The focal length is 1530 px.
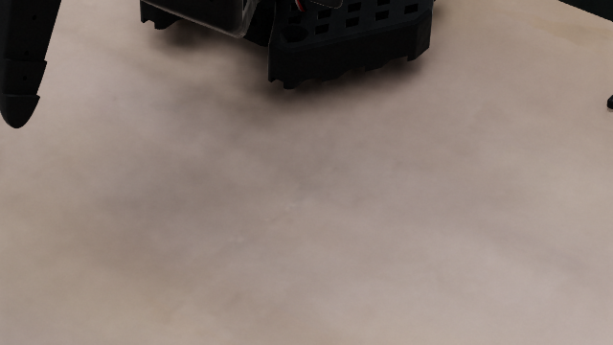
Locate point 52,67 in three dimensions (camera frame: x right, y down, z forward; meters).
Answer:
(-0.087, -0.036, 0.523)

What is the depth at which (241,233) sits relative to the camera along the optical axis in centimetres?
46.1

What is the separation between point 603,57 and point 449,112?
66mm

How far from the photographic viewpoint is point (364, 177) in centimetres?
48.2

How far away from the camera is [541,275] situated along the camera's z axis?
0.450 m

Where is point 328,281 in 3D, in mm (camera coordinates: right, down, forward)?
(6, 32, 445)

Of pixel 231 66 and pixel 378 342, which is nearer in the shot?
pixel 378 342

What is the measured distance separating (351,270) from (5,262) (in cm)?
10.1

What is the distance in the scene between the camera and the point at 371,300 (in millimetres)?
440

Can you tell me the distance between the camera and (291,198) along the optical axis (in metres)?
0.473

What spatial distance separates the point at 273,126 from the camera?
1.643 feet

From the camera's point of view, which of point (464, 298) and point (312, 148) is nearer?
point (464, 298)

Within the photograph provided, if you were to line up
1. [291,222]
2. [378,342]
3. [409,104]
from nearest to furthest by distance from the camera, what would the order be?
[378,342], [291,222], [409,104]

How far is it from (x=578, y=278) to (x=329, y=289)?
0.240 ft

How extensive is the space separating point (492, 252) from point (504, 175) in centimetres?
3.7

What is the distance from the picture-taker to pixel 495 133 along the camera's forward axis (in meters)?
0.501

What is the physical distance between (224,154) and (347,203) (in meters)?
0.045

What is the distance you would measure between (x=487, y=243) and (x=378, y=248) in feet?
0.108

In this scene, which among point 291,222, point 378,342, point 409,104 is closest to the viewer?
point 378,342

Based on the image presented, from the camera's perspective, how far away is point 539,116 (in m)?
0.509

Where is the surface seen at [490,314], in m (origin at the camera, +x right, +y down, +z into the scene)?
(0.053, 0.041, 0.437)

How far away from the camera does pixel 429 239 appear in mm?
461

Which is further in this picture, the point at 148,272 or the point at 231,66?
the point at 231,66
